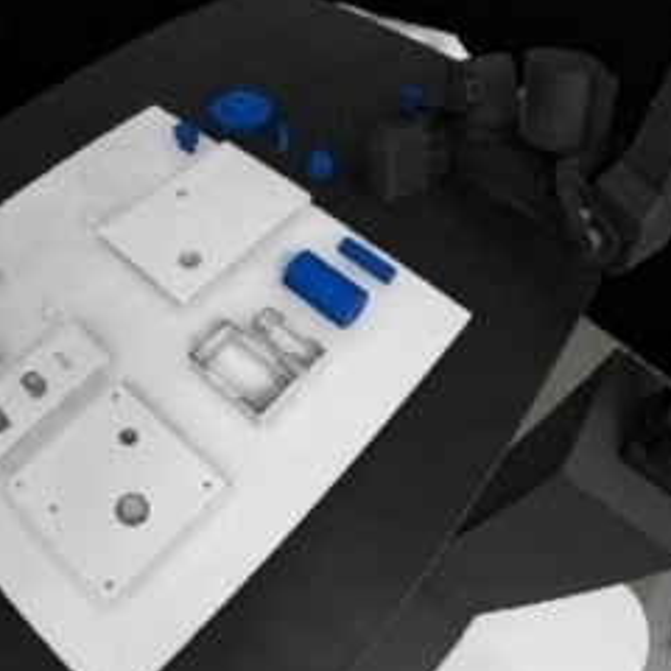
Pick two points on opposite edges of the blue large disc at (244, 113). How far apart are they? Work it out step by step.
Real size ≈ 6.2 cm
Opposite edges: (209, 113), (270, 113)
Size in pixels = 270 − 209 = 61 px
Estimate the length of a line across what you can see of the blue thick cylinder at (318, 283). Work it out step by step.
Real size ≈ 6.4 cm
Opposite edges: (290, 262), (360, 315)
Size in pixels = √((360 − 290)² + (315 − 262)²) = 88 px
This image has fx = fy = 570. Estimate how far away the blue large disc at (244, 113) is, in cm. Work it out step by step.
Distance = focal length × real size ÷ size in pixels = 570 × 6.2 ÷ 61 = 57.9 cm
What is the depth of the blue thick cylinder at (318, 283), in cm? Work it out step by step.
Distance = focal length × real size ÷ size in pixels = 570 × 6.4 ÷ 88 = 41.5 cm
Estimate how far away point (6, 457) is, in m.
0.35
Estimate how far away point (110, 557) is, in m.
0.32
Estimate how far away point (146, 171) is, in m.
0.49
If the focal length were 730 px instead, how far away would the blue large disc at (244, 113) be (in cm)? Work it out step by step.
Distance = focal length × real size ÷ size in pixels = 730 × 6.2 ÷ 61 = 74.2 cm
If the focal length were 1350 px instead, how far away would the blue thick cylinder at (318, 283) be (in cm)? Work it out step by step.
Distance = focal length × real size ÷ size in pixels = 1350 × 6.4 ÷ 88 = 98.2 cm
